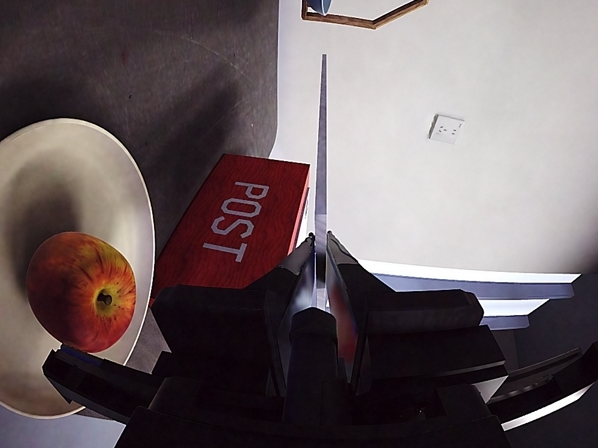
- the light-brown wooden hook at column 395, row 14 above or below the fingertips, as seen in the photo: above
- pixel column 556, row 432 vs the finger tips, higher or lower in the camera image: lower
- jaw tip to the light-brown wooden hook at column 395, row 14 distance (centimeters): 31.3
